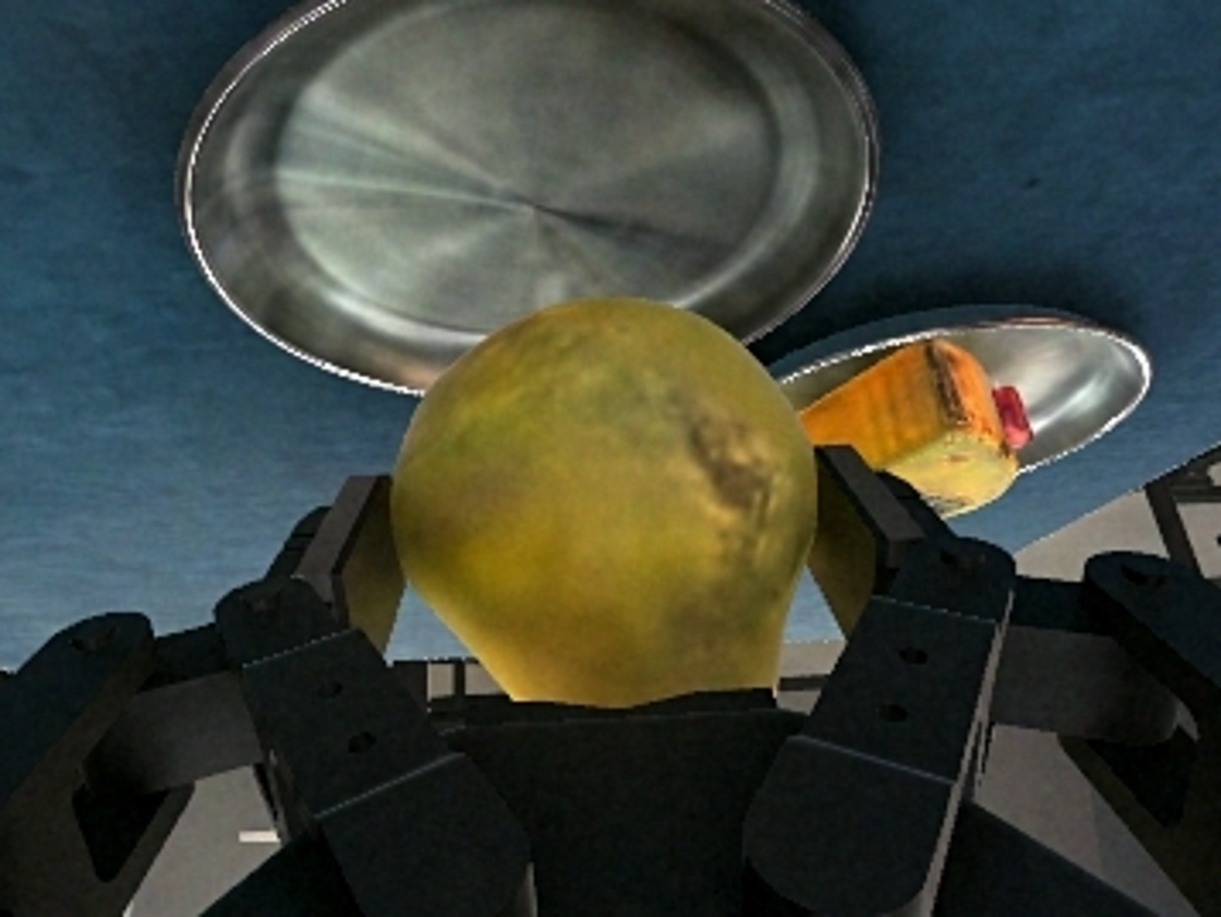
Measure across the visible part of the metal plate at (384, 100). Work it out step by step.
Physical span: about 12.8 cm
Edges: (178, 210), (872, 101)
Apparent span = sqrt((872 - 178)^2 + (210 - 101)^2) = 703 px
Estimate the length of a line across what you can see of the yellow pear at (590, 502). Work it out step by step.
Physical span: about 6.8 cm
Edges: (389, 502), (817, 502)
Apparent span = 817 - 389 = 428 px
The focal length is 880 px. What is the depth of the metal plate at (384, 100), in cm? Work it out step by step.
Distance = focal length * physical span / apparent span = 880 * 12.8 / 703 = 16.0 cm
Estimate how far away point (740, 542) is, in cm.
12.8
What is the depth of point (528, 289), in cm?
21.7
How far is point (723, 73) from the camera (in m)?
0.160
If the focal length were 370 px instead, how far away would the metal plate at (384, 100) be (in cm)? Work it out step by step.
Distance = focal length * physical span / apparent span = 370 * 12.8 / 703 = 6.7 cm
